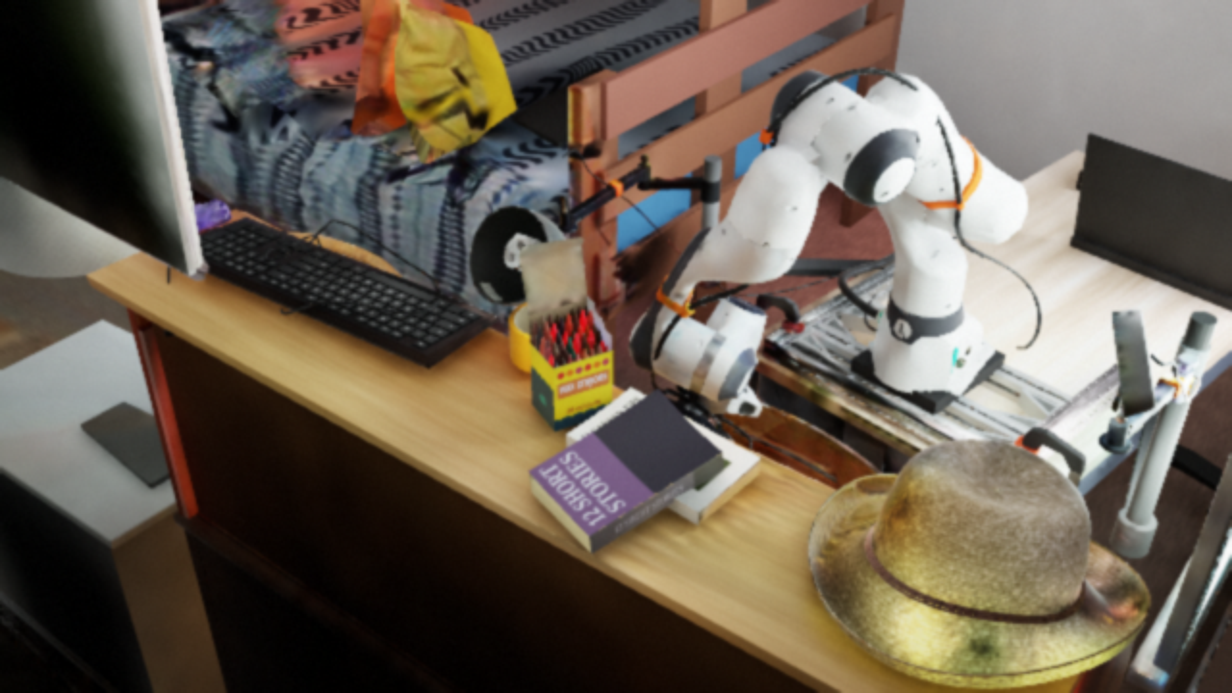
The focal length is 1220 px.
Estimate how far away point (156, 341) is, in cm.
166.0
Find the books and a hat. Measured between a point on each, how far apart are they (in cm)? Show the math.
Books: at (595, 486), depth ≈ 120.3 cm
Hat: at (961, 522), depth ≈ 104.4 cm
Difference across the image ≈ 31.5 cm
Depth difference = 120.3 − 104.4 = 15.9 cm
Total distance = √(difference across the image² + depth difference²) = √(31.5² + 15.9²) = 35.3 cm
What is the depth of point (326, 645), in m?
1.73
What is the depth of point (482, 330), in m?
1.48
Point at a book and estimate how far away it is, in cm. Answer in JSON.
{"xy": [711, 495], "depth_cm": 121.4}
